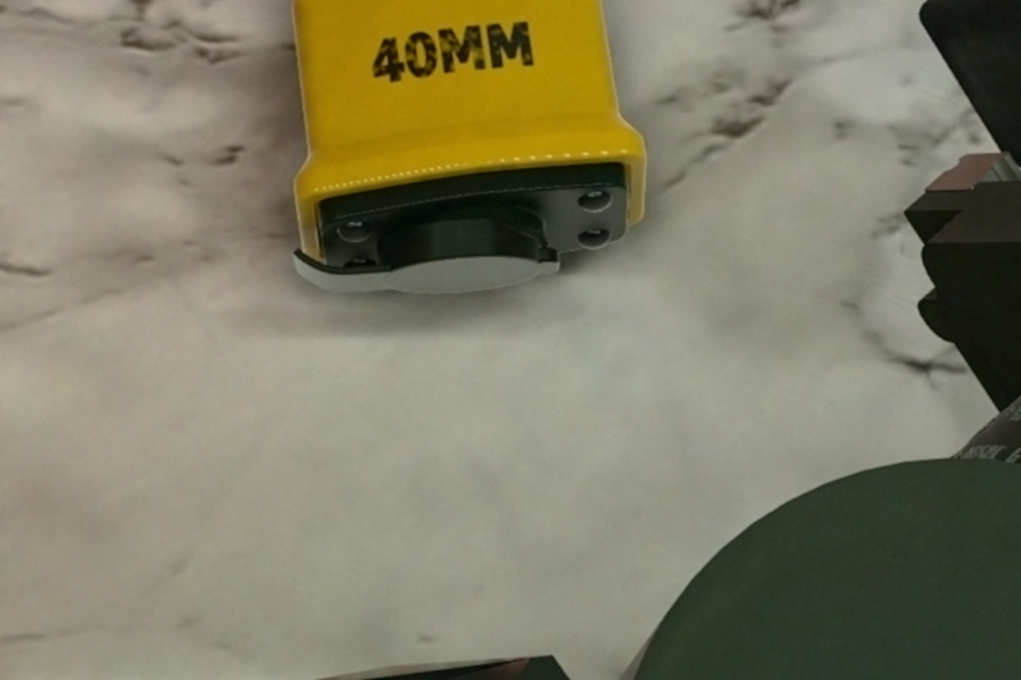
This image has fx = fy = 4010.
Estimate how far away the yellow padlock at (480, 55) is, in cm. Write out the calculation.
Physical size ~ 4.4 cm
Edge pixels: (298, 57), (609, 55)
Size in the image = sqrt((609 - 298)**2 + (57 - 55)**2) = 311 px
Distance = focal length * physical size / size in the image = 4010 * 4.4 / 311 = 56.7 cm
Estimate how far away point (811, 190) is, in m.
0.580
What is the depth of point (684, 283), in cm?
57.6
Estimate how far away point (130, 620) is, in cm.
56.4
